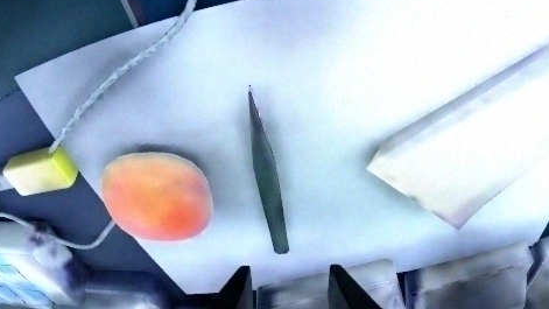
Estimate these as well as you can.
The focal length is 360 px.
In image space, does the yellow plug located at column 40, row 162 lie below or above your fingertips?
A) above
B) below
A
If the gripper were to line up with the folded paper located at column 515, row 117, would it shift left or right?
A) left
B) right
B
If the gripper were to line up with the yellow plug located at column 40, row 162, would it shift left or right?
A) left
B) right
A
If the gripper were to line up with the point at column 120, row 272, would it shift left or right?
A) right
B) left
B
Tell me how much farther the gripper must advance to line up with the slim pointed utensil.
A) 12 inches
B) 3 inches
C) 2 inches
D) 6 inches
B
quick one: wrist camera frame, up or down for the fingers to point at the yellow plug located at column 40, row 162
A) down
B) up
B
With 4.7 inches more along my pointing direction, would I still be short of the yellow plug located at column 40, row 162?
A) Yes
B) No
B
